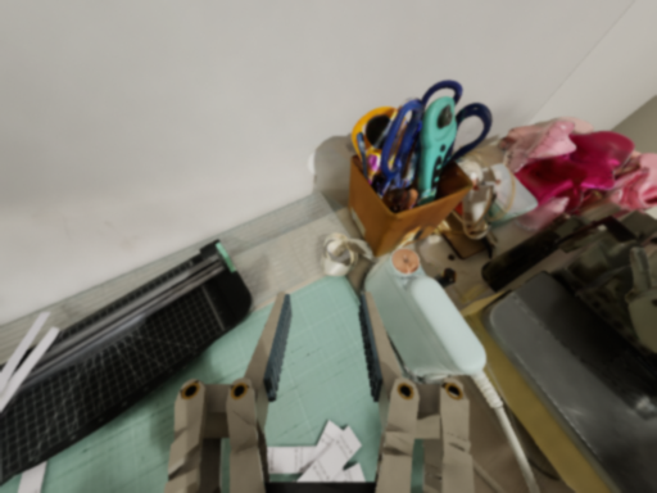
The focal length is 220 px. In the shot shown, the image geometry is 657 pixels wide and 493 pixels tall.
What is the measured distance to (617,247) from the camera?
0.257 meters

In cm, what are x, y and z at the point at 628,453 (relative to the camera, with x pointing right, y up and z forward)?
(26.4, -18.3, 19.0)

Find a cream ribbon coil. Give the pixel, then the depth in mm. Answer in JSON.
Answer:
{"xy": [331, 270], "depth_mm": 351}

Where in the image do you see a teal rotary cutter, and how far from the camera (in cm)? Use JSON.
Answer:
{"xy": [435, 127], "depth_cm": 26.4}

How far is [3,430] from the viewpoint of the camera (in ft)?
0.856

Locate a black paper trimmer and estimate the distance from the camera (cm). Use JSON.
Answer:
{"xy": [196, 294], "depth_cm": 33.3}

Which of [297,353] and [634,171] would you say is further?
[634,171]

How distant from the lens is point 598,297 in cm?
21.6

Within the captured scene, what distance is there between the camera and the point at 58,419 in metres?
0.266

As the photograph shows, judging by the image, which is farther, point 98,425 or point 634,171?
point 634,171

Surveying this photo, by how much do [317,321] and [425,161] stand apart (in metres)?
0.273

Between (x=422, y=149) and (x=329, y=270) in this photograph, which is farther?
(x=329, y=270)

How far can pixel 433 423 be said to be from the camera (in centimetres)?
8.4

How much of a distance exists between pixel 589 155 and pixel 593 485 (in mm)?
461

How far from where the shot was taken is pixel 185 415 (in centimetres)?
7.5

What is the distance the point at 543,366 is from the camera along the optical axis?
8.62 inches

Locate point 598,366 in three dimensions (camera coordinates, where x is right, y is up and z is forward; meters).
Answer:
(0.275, -0.122, 0.219)

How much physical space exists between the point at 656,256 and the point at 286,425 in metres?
0.417

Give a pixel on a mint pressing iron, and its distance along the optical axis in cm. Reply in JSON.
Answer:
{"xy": [430, 353], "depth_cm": 24.2}

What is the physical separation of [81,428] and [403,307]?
418 mm

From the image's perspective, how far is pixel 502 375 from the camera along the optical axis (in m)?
0.256
